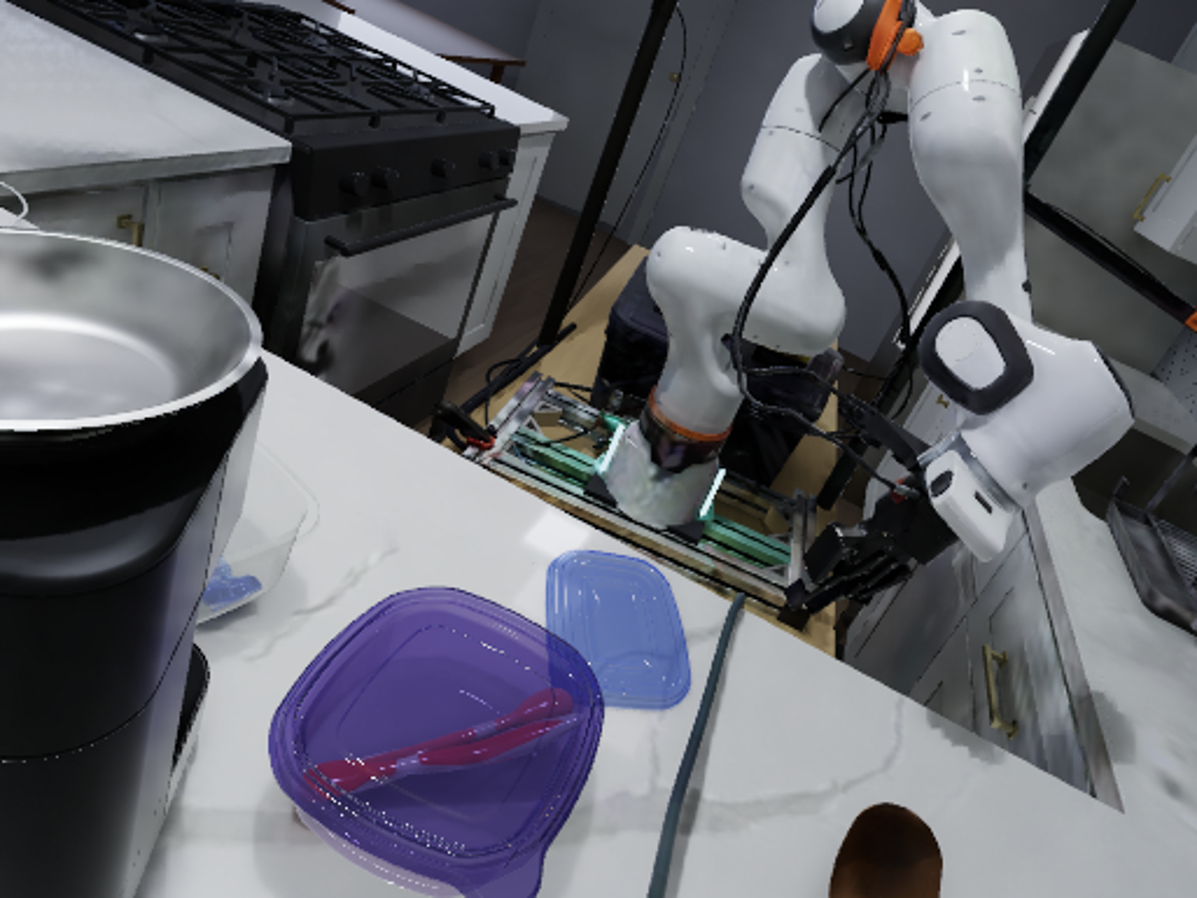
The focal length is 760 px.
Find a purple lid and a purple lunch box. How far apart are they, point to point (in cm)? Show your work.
Purple lid: at (411, 770), depth ~ 41.6 cm
Purple lunch box: at (367, 864), depth ~ 40.3 cm
Gap in the image plane ~ 4.5 cm
Depth gap = 41.6 - 40.3 = 1.3 cm
Distance = sqrt(gap in the image plane**2 + depth gap**2) = sqrt(4.5**2 + 1.3**2) = 4.7 cm
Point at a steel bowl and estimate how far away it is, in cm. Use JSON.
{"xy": [36, 299], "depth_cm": 31.2}
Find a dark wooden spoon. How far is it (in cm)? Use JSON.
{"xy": [901, 887], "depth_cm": 49.8}
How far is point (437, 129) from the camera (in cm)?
166.5
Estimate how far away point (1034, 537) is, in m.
1.15
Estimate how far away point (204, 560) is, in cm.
31.2
